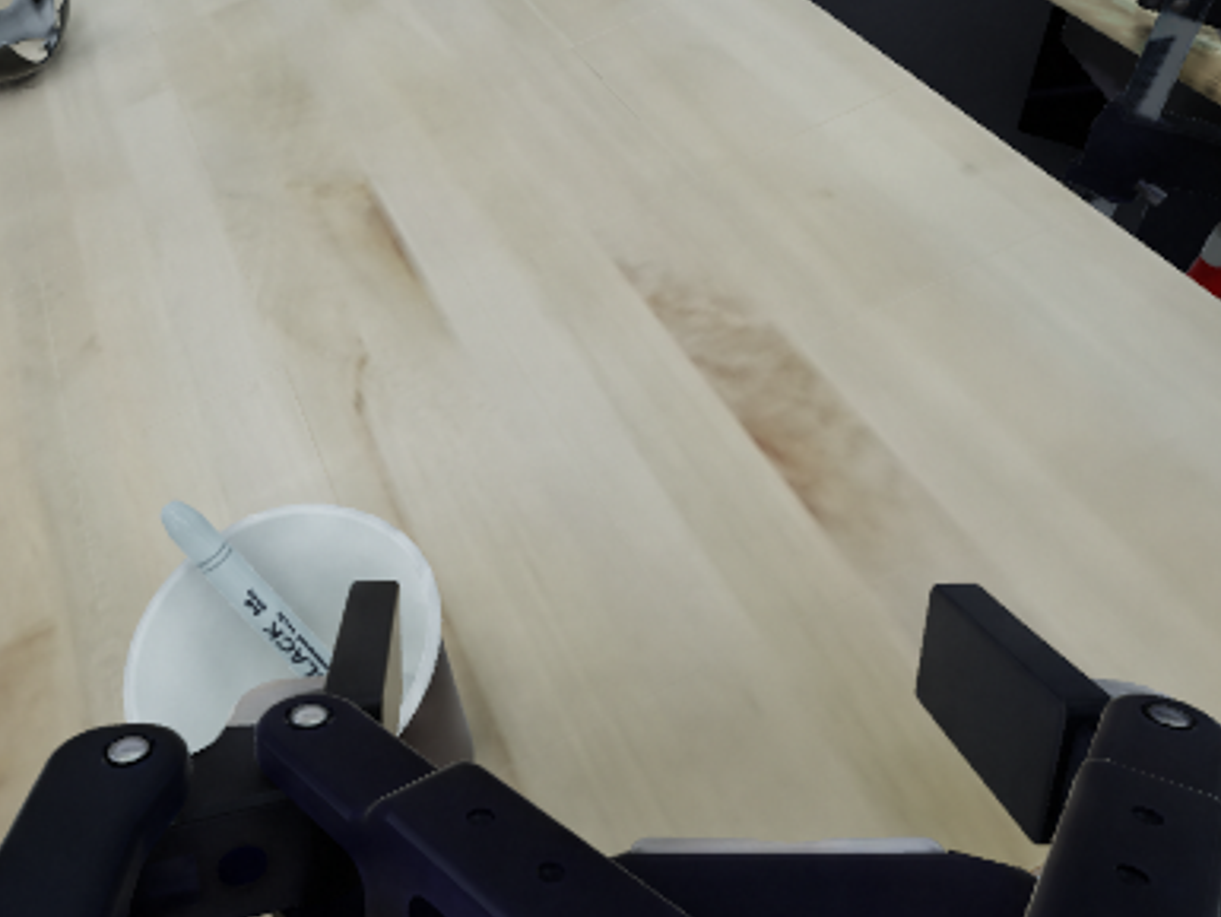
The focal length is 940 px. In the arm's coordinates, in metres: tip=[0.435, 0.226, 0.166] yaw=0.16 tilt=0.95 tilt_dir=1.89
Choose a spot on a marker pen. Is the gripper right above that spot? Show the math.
Marker pen: at (188, 525)
Spot straight below the gripper: (686, 839)
Offset right in the picture ≈ -0.124 m
Offset up in the picture ≈ 0.062 m
Picture right, in the arm's axes = (cos(yaw), sin(yaw)) = (cos(0.16), sin(0.16)) = (0.987, 0.159)
Picture up, in the arm's axes = (-sin(yaw), cos(yaw)) = (-0.159, 0.987)
Move = offset right * picture right + offset up * picture up = -0.124 * (0.987, 0.159) + 0.062 * (-0.159, 0.987) = (-0.132, 0.041) m
Goal = tip + move = (0.435, 0.226) + (-0.132, 0.041) = (0.303, 0.267) m
Length of the move = sqrt((-0.132)^2 + 0.041^2) = 0.138 m
Lined up (within 0.02 m)? 0.138 >= 0.02, so no
